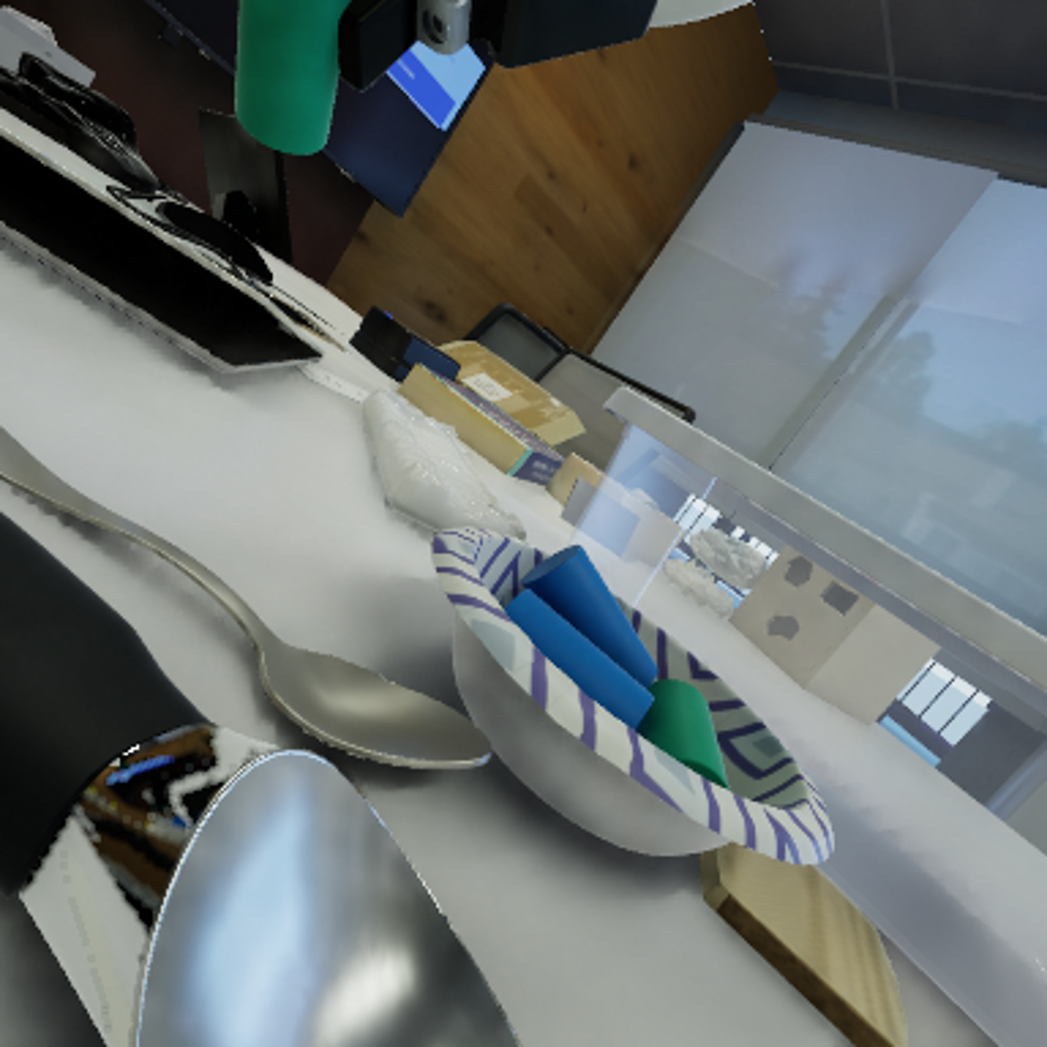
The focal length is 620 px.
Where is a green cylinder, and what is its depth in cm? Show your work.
Location: (279, 72)
Opposite edges: (237, 73), (337, 78)
Span in pixels = sqrt((337 - 237)^2 + (78 - 73)^2) = 100 px
True span ≈ 2.8 cm
Depth = focal length * true span / span in pixels = 620 * 2.8 / 100 = 17.4 cm
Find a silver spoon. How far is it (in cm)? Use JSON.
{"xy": [429, 734], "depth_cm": 15.0}
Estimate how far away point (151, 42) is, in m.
1.36
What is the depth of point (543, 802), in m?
0.17
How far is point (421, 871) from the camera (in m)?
0.12
